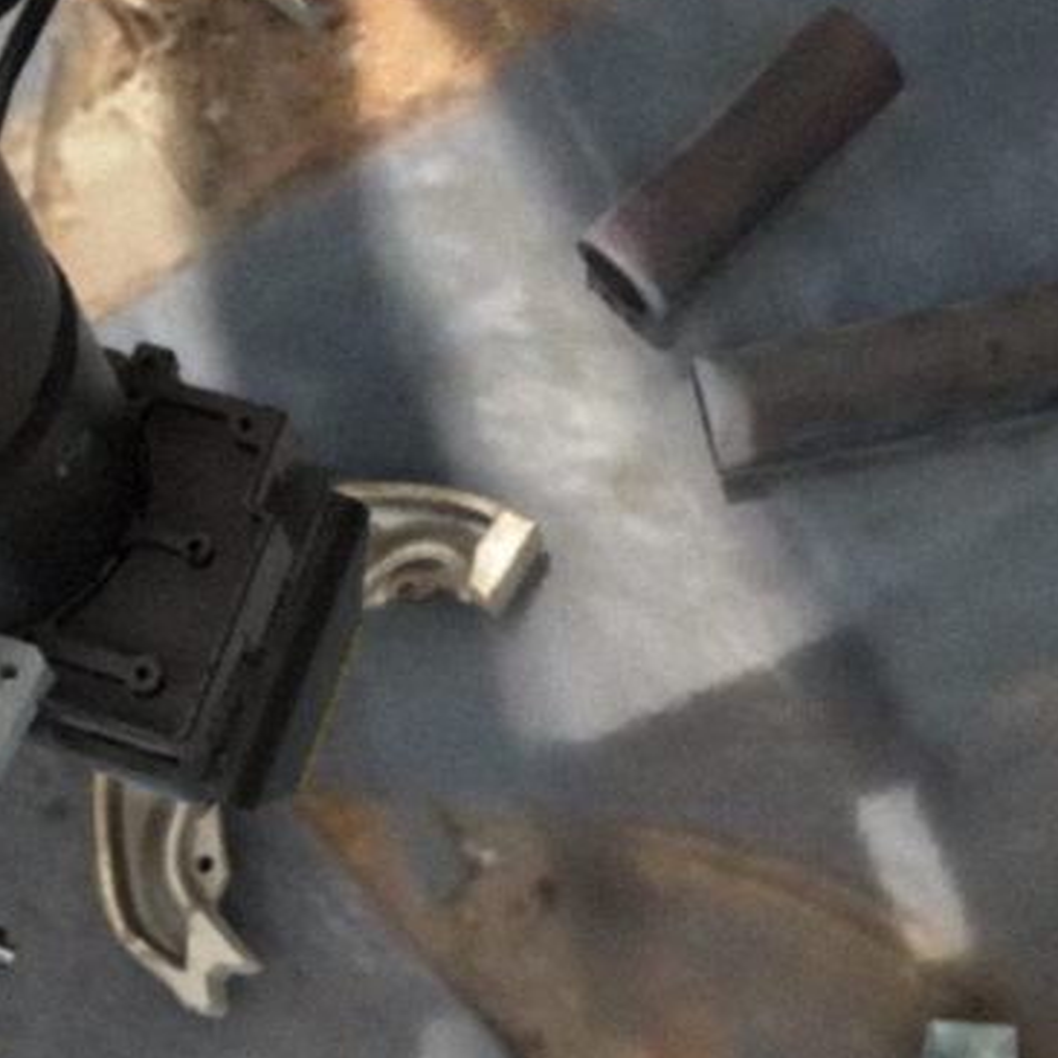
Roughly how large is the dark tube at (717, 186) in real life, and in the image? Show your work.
Physical span: about 8.2 cm
Opposite edges: (608, 290), (876, 35)
Apparent span = sqrt((876 - 608)^2 + (290 - 35)^2) = 370 px
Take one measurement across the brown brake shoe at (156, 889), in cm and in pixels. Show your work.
Physical span: about 2.8 cm
Opposite edges: (101, 904), (228, 870)
Apparent span = sqrt((228 - 101)^2 + (904 - 870)^2) = 131 px
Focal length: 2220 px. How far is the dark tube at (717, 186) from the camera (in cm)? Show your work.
Distance = focal length * physical span / apparent span = 2220 * 8.2 / 370 = 49.2 cm
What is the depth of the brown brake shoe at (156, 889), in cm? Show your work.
Distance = focal length * physical span / apparent span = 2220 * 2.8 / 131 = 47.5 cm
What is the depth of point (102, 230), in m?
0.541
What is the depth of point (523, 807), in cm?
48.1
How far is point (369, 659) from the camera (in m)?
0.497
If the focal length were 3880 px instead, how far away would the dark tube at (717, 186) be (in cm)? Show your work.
Distance = focal length * physical span / apparent span = 3880 * 8.2 / 370 = 86.0 cm
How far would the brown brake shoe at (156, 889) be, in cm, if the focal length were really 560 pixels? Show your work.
Distance = focal length * physical span / apparent span = 560 * 2.8 / 131 = 12.0 cm
